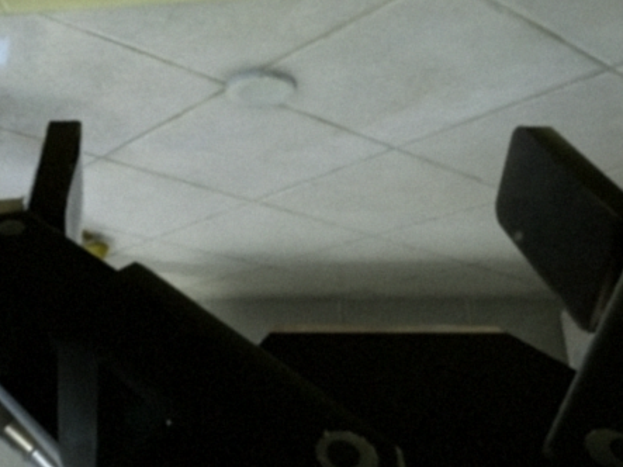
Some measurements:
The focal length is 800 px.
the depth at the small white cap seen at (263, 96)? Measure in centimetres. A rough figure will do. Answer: roughly 35 cm
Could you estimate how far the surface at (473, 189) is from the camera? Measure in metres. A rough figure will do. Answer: roughly 0.49 m
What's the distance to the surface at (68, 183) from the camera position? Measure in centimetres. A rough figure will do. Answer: roughly 13 cm
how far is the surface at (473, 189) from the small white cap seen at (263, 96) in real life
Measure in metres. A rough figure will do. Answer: roughly 0.18 m
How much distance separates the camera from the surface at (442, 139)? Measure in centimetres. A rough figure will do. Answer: roughly 42 cm
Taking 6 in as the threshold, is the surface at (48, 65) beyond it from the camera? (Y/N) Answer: Y
